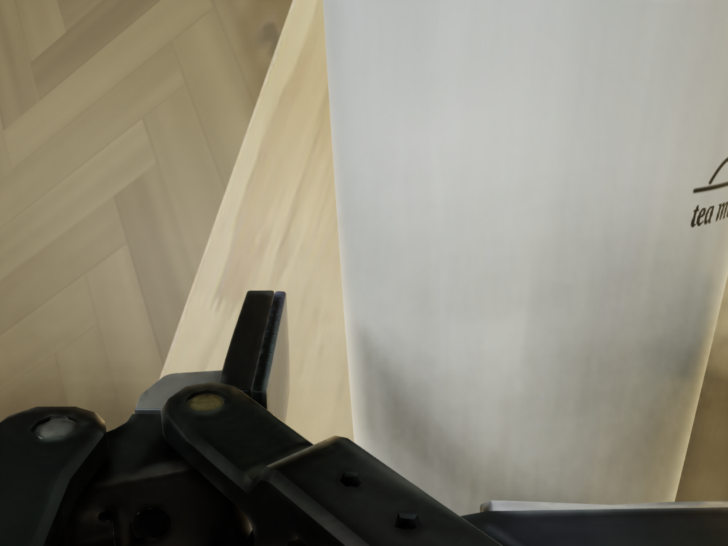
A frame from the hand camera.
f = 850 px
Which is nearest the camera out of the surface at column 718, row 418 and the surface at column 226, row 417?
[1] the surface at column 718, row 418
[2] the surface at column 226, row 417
[2] the surface at column 226, row 417
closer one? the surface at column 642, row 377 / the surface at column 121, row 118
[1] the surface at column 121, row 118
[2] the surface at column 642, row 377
[2] the surface at column 642, row 377
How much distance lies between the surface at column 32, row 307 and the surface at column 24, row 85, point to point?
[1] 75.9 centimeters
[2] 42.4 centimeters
[2] 42.4 centimeters
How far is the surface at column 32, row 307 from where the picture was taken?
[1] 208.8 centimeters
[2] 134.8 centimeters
[2] 134.8 centimeters
